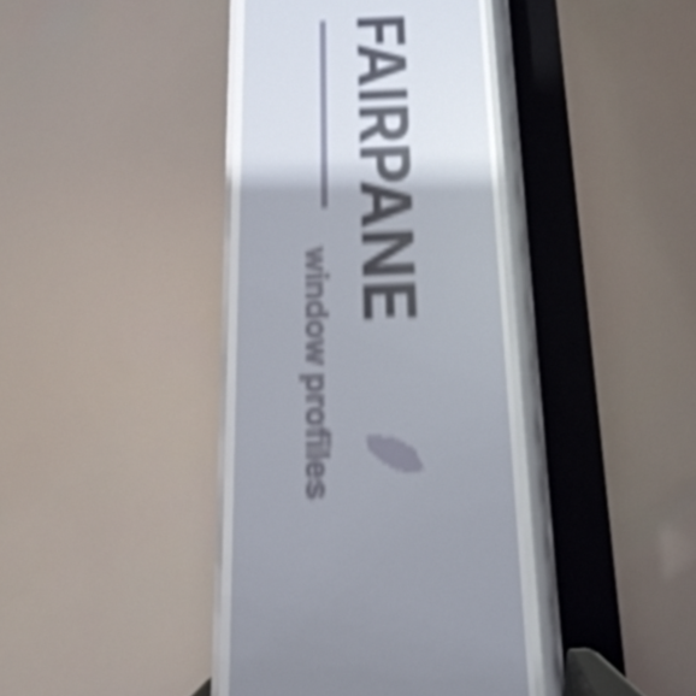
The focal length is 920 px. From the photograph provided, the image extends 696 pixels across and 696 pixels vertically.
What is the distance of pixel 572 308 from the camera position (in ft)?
0.411

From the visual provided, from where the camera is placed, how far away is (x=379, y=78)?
114 mm

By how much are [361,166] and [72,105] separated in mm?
97

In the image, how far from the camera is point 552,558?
0.387 ft

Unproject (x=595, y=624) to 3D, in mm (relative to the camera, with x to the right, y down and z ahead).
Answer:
(31, 34, 112)

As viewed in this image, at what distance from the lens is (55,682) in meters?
0.156

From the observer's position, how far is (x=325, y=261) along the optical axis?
0.350 ft

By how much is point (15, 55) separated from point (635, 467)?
0.145 meters

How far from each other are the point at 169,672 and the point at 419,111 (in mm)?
101

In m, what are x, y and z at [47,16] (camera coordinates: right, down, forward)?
(-0.061, -0.067, 0.191)

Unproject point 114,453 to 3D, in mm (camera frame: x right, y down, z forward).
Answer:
(-41, 19, 166)

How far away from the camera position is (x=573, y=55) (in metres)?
0.181

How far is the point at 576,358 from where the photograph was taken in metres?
0.123

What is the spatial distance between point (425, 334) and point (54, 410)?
0.091 m

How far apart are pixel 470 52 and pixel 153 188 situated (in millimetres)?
84

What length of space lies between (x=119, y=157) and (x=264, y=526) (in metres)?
0.107

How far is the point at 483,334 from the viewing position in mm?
102

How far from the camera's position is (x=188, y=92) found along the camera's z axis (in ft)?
0.604
